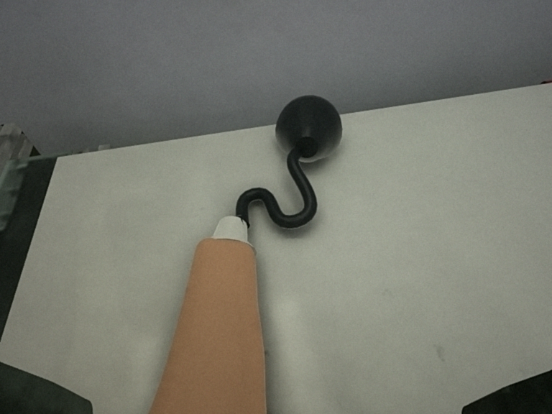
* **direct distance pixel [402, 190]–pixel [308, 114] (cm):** 10.0
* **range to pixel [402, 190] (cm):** 24.4
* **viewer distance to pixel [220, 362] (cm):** 13.3
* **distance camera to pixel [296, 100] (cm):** 25.2
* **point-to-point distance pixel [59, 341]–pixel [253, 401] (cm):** 12.2
